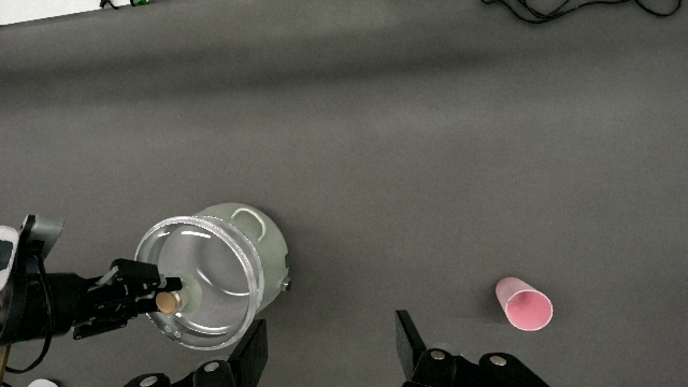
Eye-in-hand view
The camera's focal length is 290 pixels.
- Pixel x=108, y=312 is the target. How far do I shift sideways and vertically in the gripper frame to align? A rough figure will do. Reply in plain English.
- It's 12 inches left and 4 inches down.
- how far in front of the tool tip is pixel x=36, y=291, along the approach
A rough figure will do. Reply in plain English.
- Still 6 inches.
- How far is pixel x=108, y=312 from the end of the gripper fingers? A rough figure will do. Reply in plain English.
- approx 16 inches
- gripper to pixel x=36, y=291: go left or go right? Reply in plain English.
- I'd say left.
